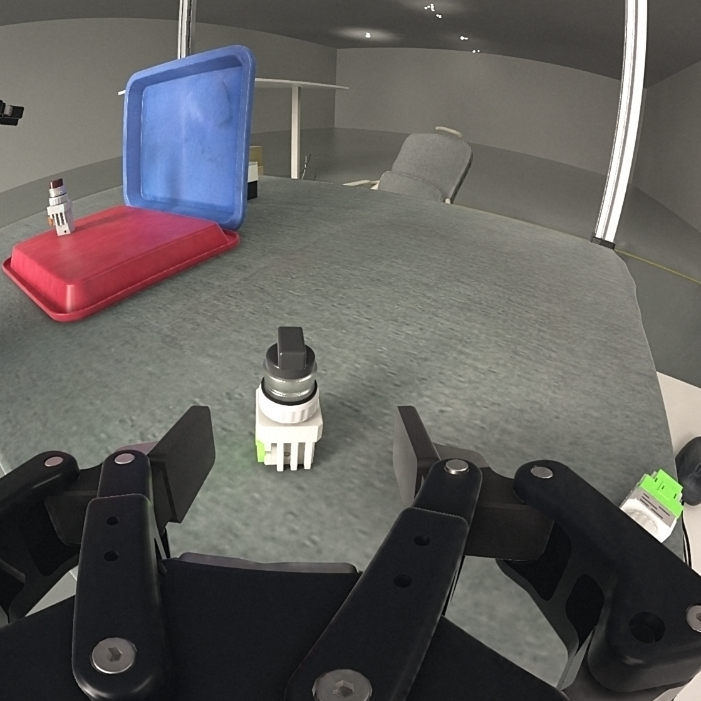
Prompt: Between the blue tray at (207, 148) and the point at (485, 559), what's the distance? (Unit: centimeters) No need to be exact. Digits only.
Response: 57

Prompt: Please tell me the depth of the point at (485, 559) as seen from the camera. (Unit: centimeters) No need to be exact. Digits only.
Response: 15

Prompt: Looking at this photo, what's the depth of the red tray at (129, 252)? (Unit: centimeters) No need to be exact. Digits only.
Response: 36

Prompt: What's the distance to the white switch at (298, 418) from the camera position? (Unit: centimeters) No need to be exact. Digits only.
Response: 17

